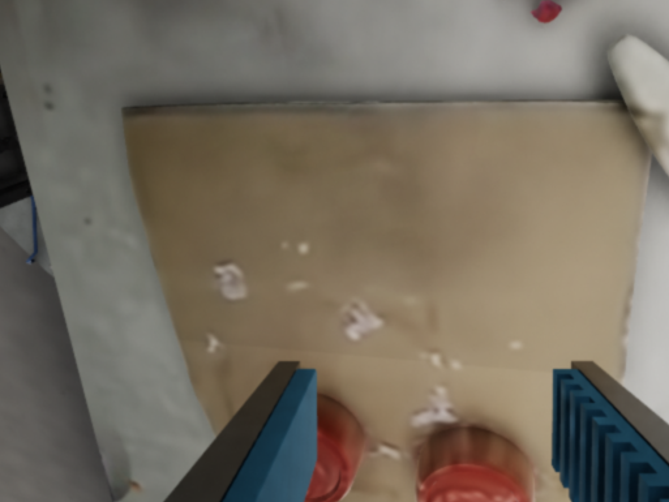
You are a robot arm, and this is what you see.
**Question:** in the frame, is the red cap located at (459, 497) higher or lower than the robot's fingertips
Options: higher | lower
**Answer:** lower

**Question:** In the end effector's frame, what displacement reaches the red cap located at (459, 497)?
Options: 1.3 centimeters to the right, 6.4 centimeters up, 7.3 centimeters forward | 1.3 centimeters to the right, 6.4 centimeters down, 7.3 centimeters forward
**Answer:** 1.3 centimeters to the right, 6.4 centimeters down, 7.3 centimeters forward

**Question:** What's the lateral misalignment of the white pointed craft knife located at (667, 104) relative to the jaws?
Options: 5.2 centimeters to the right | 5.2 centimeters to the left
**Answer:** 5.2 centimeters to the right

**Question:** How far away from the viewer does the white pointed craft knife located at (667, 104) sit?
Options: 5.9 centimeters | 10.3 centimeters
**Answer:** 10.3 centimeters

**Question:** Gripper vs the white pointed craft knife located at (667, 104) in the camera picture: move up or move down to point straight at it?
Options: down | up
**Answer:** up

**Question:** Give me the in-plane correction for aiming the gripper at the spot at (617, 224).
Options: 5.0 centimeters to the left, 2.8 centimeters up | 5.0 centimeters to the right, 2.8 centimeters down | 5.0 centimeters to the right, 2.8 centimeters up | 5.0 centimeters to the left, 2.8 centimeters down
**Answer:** 5.0 centimeters to the right, 2.8 centimeters up

